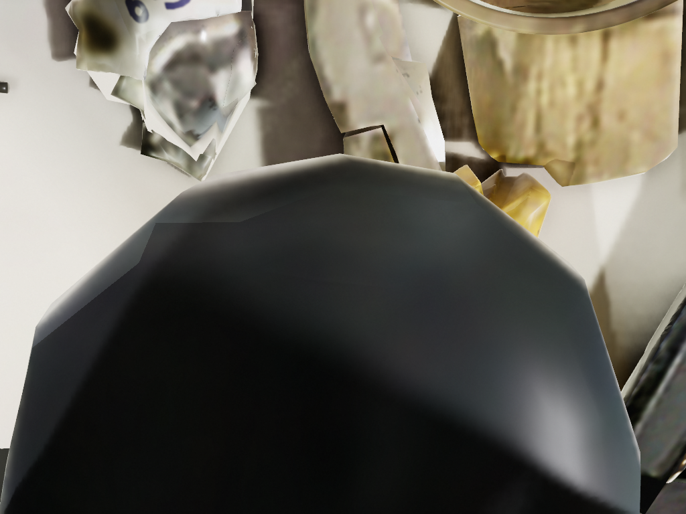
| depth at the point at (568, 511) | 7 cm. |
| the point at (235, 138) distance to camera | 19 cm. |
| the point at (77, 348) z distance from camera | 7 cm. |
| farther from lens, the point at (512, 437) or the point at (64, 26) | The point at (64, 26). |
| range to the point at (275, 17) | 18 cm. |
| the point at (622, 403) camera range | 7 cm. |
